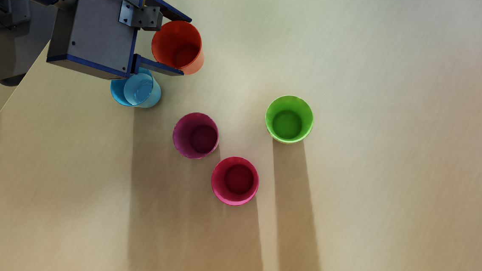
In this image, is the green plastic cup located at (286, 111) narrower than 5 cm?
no
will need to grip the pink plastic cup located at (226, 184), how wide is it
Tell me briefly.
7.7 cm, roughly.
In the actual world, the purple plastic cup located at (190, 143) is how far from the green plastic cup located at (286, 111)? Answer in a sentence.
I'd say 18.8 cm.
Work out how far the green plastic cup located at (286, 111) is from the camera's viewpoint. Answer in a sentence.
It's about 65.5 cm away.
